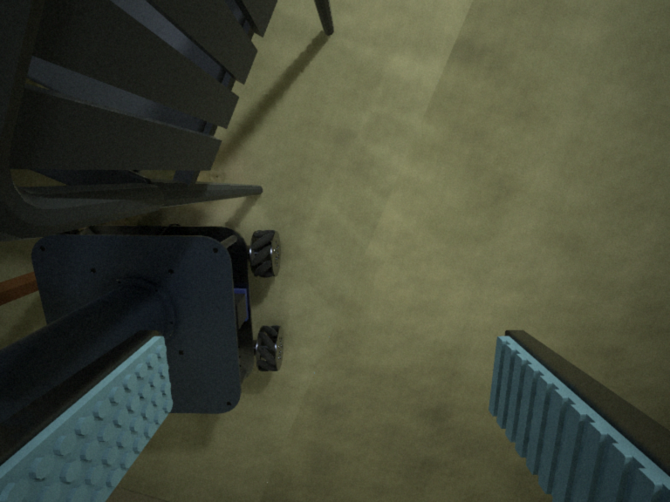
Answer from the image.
### Does the point at (66,310) or the point at (27,148) sit farther from the camera? Answer in a sentence.
The point at (66,310), it's more distant.

### camera-to-point at (438,376) minus camera-to-point at (94,220)? Answer in a sentence.
The point at (438,376) is farther by 80 cm.

### How far off is the point at (421,439) from the point at (66,310)? Answer in a sentence.
It comes to 122 cm.

### If I'm looking through this camera, how far away is the point at (51,106)? Answer in a sentence.
I'd say 22 cm.

### how far away is the point at (431,365) from the camera in this shot
Answer in a sentence.
It's about 112 cm away.

